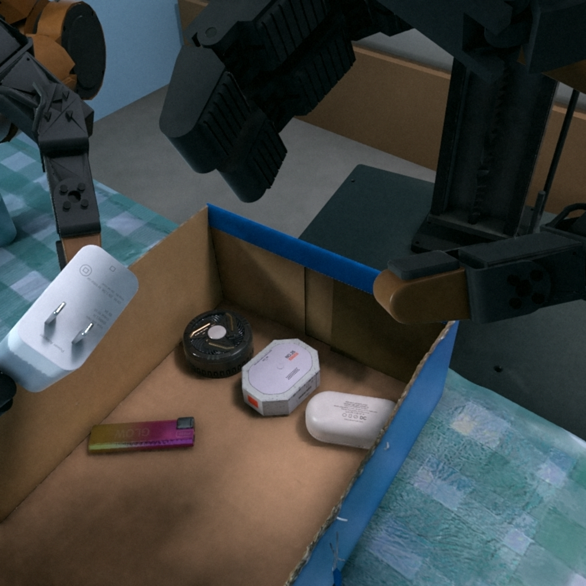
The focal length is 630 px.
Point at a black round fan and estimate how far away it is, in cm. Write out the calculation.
Location: (230, 343)
Edge pixels: (184, 350), (252, 337)
Span in pixels = sqrt((252 - 184)^2 + (350 - 337)^2) = 69 px
Physical span ≈ 5.9 cm
Depth = focal length * physical span / span in pixels = 630 * 5.9 / 69 = 53.9 cm
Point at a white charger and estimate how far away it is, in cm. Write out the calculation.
Location: (49, 357)
Edge pixels: (38, 298), (95, 346)
Span in pixels = sqrt((95 - 38)^2 + (346 - 298)^2) = 75 px
Physical span ≈ 2.9 cm
Depth = focal length * physical span / span in pixels = 630 * 2.9 / 75 = 24.4 cm
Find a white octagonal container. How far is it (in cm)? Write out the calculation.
Location: (285, 361)
Edge pixels: (249, 405), (311, 346)
Span in pixels = sqrt((311 - 249)^2 + (405 - 346)^2) = 86 px
Physical span ≈ 7.1 cm
Depth = focal length * physical span / span in pixels = 630 * 7.1 / 86 = 52.0 cm
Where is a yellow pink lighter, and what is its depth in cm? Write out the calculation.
Location: (110, 434)
Edge pixels: (89, 438), (195, 431)
Span in pixels = sqrt((195 - 89)^2 + (438 - 431)^2) = 106 px
Physical span ≈ 8.1 cm
Depth = focal length * physical span / span in pixels = 630 * 8.1 / 106 = 48.1 cm
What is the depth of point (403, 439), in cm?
44.4
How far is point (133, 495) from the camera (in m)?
0.466
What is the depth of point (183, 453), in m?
0.490
